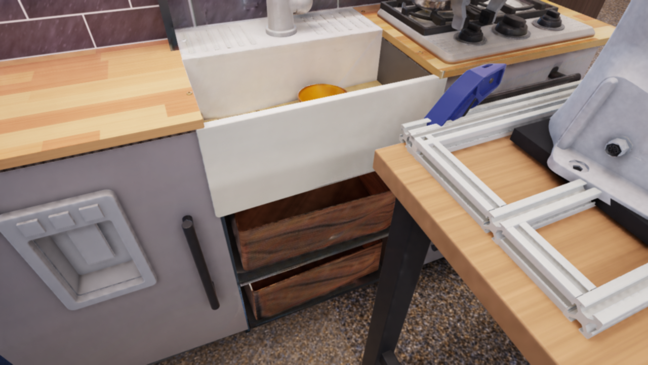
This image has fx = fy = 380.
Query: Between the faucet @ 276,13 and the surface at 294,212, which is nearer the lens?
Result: faucet @ 276,13
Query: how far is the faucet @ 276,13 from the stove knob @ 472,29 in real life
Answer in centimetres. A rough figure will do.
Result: 29
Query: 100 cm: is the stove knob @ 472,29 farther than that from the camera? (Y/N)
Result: N
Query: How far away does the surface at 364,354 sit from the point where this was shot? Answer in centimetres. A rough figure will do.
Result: 66
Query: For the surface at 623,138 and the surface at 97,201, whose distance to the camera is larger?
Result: surface at 97,201
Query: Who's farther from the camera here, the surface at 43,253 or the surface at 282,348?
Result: surface at 282,348
